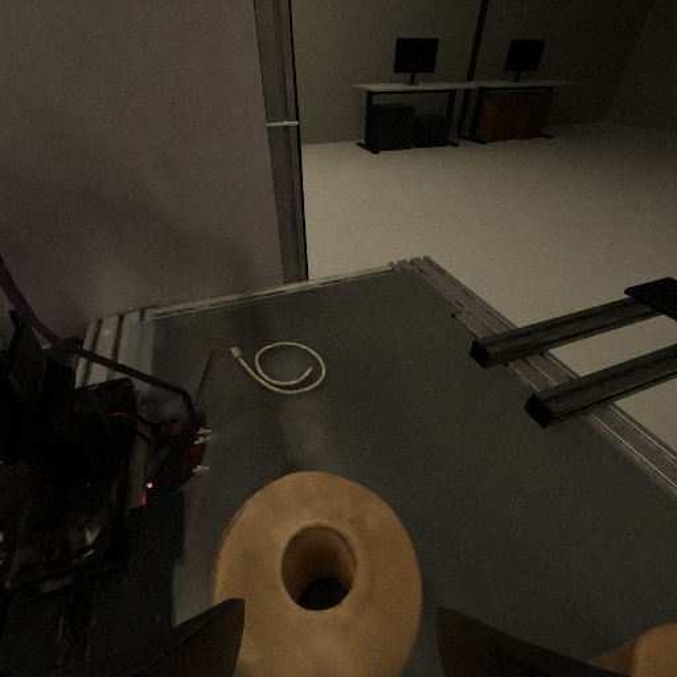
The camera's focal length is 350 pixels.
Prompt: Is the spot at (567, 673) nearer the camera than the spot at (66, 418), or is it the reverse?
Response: The spot at (567, 673).

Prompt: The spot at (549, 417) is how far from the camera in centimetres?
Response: 37.0 cm.

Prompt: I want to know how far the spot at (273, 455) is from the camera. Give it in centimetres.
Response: 35.6 cm.

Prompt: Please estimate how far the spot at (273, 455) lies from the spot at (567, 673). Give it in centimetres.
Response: 31.9 cm.

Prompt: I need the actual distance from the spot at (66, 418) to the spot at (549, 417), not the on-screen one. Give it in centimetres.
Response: 44.9 cm.

